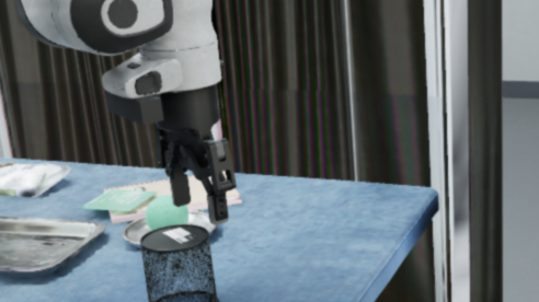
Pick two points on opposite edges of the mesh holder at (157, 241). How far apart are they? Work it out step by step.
True span ~ 8.8 cm
Edges: (145, 278), (213, 270)
Apparent span = sqrt((213 - 145)**2 + (278 - 270)**2) = 68 px
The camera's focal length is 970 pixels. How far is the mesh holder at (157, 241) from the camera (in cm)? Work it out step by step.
Distance = focal length * true span / apparent span = 970 * 8.8 / 68 = 125.5 cm
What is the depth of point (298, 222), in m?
1.462
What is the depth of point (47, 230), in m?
1.470
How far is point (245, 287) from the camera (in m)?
1.258
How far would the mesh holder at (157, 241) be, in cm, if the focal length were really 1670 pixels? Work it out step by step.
Distance = focal length * true span / apparent span = 1670 * 8.8 / 68 = 216.1 cm
